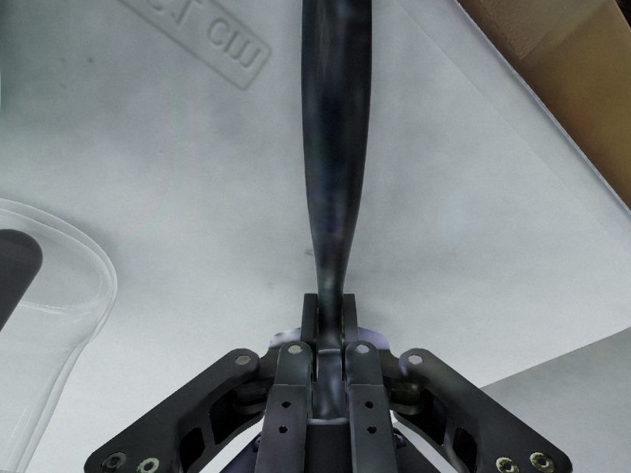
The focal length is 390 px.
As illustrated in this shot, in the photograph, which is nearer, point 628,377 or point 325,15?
point 325,15

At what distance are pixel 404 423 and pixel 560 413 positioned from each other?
0.389m

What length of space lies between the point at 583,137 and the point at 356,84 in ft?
0.484

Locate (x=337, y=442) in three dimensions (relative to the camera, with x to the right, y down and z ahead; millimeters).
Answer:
(6, 58, 108)

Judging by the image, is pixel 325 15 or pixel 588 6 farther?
pixel 588 6

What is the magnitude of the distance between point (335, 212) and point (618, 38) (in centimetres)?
13.9

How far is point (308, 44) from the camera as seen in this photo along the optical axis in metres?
0.094

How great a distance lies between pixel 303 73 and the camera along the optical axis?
0.098 m

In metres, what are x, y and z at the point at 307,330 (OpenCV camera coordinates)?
(-0.003, 0.038, 0.157)

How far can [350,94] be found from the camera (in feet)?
0.325

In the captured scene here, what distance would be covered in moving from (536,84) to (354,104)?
11.4cm

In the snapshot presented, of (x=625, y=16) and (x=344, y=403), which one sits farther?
(x=625, y=16)

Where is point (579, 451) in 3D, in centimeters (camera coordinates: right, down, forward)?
(27.5, 22.4, 38.6)

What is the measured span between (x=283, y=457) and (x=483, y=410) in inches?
2.42

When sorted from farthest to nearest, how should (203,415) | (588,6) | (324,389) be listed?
(324,389), (588,6), (203,415)

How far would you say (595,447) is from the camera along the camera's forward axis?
0.377m

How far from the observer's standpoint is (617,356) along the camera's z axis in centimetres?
40.0

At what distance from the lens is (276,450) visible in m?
0.100

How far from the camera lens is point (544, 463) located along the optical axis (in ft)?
0.320

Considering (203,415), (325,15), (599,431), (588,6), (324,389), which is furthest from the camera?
(599,431)

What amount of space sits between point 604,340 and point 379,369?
0.420 metres

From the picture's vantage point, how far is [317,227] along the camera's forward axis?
129 mm

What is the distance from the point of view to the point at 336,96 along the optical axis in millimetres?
99
